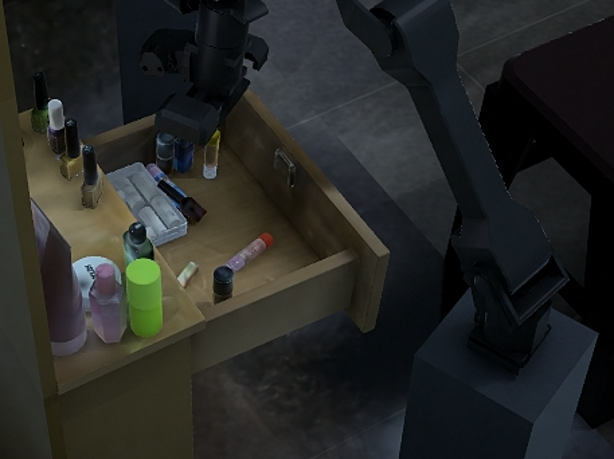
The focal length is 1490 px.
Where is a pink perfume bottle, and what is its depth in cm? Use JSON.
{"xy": [102, 309], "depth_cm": 148.5}
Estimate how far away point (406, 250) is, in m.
2.454
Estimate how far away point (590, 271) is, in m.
2.075
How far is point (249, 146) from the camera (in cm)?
186.2
